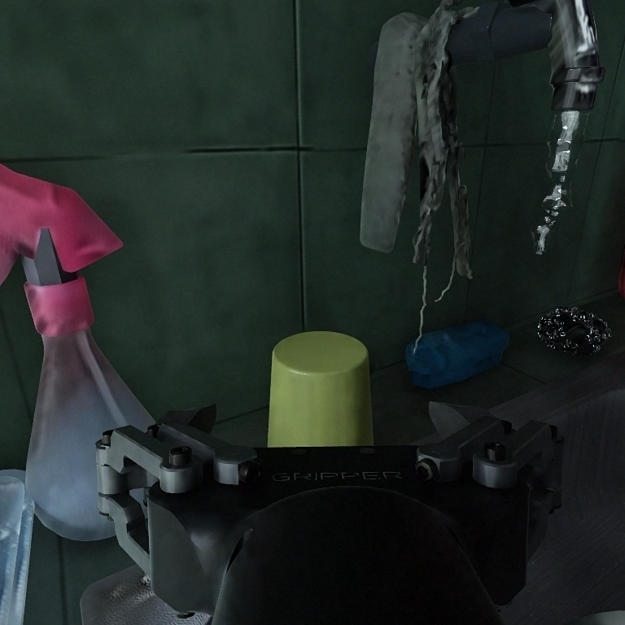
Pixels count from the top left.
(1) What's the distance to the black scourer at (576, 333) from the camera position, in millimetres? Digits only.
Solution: 462
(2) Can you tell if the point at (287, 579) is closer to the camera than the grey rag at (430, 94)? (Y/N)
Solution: Y.
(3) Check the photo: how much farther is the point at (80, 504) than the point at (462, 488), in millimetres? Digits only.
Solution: 140
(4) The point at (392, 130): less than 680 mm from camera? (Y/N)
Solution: Y.
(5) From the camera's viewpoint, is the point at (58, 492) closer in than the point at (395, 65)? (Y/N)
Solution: Y.
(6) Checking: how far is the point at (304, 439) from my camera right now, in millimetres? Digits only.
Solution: 292
